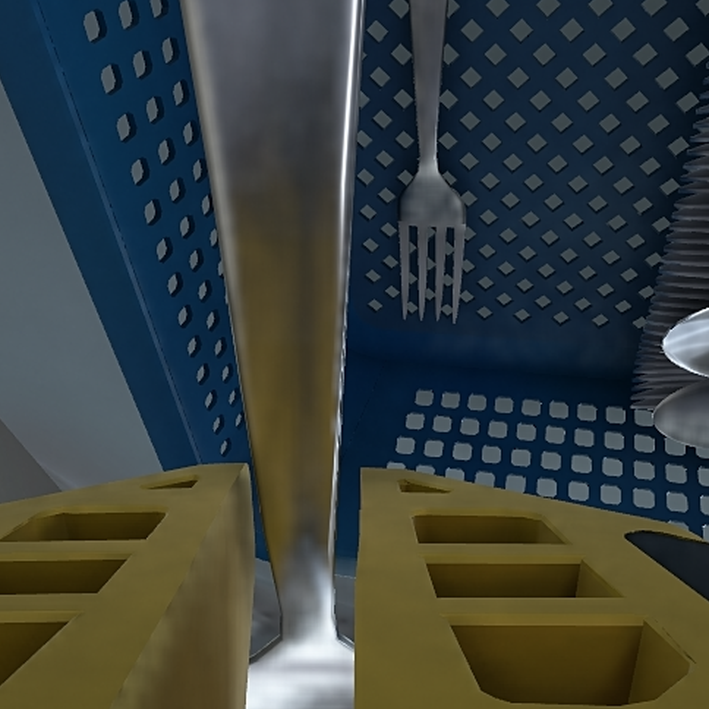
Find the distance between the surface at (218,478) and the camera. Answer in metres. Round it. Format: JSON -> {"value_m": 0.08}
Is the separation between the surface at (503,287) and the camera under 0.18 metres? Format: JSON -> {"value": false}
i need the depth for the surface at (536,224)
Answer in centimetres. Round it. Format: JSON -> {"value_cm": 31}
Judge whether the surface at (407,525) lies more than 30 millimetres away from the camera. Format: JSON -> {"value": true}
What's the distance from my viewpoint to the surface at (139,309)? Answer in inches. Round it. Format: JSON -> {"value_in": 9}
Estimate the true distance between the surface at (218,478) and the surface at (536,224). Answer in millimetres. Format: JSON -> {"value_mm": 253}
